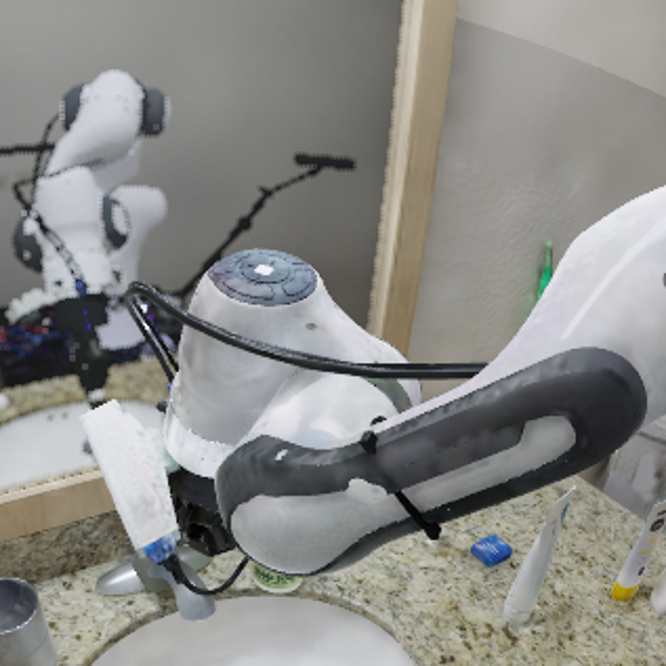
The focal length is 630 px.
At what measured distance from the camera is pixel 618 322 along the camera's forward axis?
267mm

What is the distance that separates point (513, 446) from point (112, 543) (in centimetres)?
61.5

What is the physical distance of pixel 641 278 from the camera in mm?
268

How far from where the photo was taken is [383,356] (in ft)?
1.388

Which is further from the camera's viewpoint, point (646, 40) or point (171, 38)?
point (646, 40)

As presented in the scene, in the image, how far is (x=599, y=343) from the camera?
0.875ft

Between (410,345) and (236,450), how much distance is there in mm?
625

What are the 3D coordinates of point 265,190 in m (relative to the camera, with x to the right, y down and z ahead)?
(-0.075, -0.164, 0.707)

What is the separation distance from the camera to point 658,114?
116.5 centimetres

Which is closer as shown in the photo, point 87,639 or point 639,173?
point 87,639

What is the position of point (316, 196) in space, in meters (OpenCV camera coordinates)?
(-0.019, -0.166, 0.751)

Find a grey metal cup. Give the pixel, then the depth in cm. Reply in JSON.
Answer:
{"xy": [17, 660], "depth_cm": 49.4}

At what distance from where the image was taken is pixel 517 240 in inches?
40.20

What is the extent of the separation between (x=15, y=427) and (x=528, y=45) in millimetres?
880

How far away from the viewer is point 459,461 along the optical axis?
0.951ft

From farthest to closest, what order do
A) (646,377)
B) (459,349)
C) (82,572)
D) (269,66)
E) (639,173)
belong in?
(639,173) → (459,349) → (82,572) → (269,66) → (646,377)

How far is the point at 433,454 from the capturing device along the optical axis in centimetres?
29.2

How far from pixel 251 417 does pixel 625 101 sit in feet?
3.360
